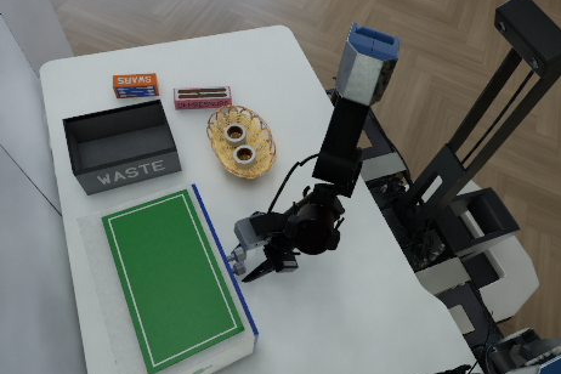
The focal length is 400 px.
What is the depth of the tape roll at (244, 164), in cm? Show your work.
True span: about 4.8 cm
Edge pixels: (244, 145), (244, 168)
Span in pixels = 168 - 145 = 23 px
Depth = focal length * true span / span in pixels = 400 * 4.8 / 23 = 83.5 cm
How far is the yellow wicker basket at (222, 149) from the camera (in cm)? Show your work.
True span: about 12.1 cm
Edge pixels: (215, 154), (268, 127)
Span in pixels = sqrt((268 - 215)^2 + (154 - 127)^2) = 59 px
Depth = focal length * true span / span in pixels = 400 * 12.1 / 59 = 82.0 cm
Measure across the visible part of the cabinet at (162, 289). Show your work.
True span: about 22.6 cm
Edge pixels: (100, 306), (245, 267)
Span in pixels = sqrt((245 - 100)^2 + (306 - 267)^2) = 150 px
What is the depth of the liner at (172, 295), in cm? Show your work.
True span: about 23.2 cm
Edge pixels: (137, 205), (196, 353)
Span in pixels = sqrt((196 - 137)^2 + (353 - 205)^2) = 159 px
Depth = focal length * true span / span in pixels = 400 * 23.2 / 159 = 58.4 cm
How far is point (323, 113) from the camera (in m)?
0.95
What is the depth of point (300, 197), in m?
0.82
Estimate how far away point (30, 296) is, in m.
0.51
